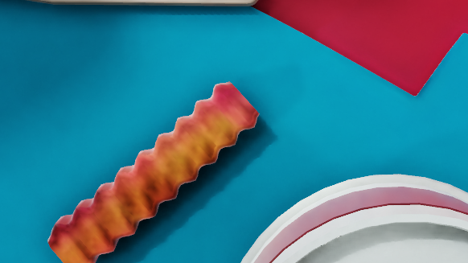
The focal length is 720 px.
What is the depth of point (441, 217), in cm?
9.4
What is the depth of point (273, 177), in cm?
19.5
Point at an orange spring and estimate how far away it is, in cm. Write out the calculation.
Location: (134, 197)
Opposite edges: (59, 258), (245, 99)
Span in the image = √((245 − 59)² + (258 − 99)²) = 245 px
Physical span ≈ 6.1 cm
Distance from the camera = focal length × physical span / span in the image = 720 × 6.1 / 245 = 17.9 cm
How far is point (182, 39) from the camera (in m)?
0.206
